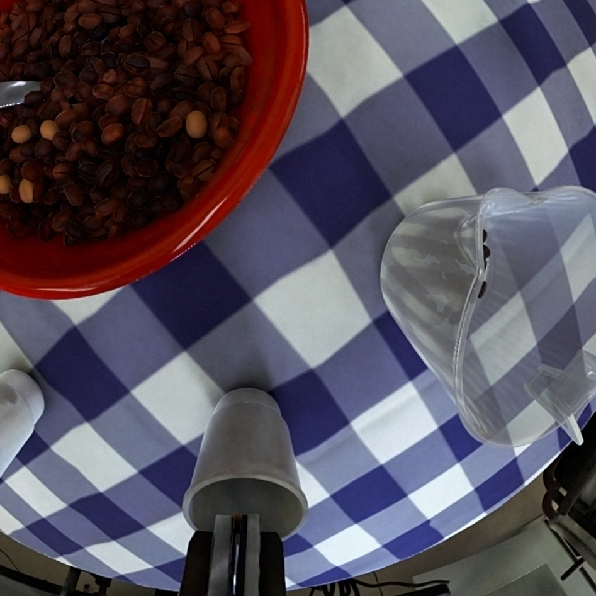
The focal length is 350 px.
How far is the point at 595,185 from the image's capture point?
0.17 m

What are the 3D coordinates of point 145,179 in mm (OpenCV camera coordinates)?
(-53, -42, 111)

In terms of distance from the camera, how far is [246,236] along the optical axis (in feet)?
0.50

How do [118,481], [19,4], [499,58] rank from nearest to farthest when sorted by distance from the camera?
[19,4] → [499,58] → [118,481]

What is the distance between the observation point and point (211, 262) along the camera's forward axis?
152 millimetres

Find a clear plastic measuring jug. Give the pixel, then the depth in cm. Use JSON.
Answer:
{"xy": [503, 367], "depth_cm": 13.6}

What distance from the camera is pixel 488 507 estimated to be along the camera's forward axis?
23.2cm

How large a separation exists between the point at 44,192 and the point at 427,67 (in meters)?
0.18

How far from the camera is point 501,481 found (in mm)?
225

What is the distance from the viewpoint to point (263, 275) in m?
0.16

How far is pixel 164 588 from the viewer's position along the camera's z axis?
222mm

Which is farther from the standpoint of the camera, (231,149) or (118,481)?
(118,481)

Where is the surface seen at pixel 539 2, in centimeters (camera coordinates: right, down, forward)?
(16.0, -17.9, 13.0)

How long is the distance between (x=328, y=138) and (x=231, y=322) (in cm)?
9.4

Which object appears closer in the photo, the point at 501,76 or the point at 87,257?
the point at 87,257

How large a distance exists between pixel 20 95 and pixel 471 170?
0.21m

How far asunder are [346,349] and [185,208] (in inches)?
4.09

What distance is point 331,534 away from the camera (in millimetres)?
214
